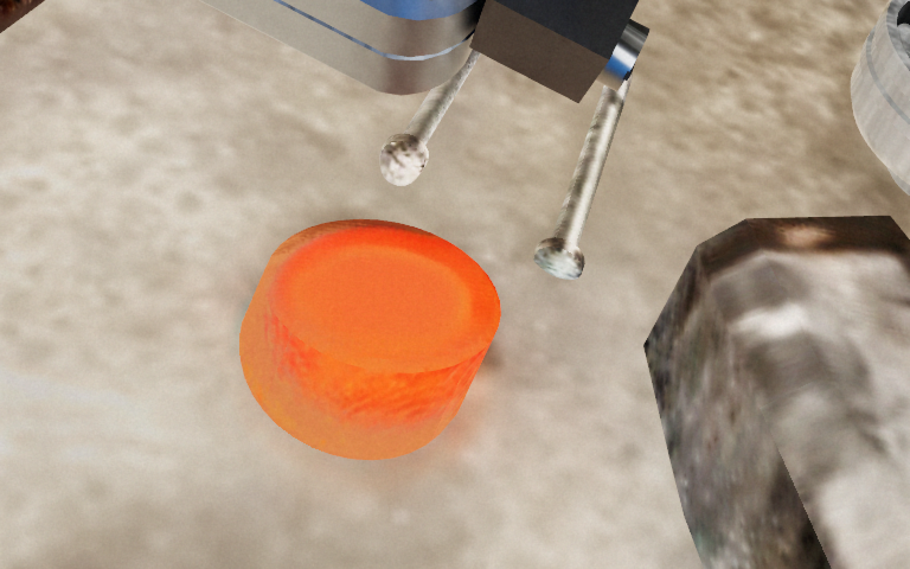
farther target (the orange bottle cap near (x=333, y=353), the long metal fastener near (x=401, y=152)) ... The long metal fastener.
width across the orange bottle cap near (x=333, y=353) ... 36 mm.
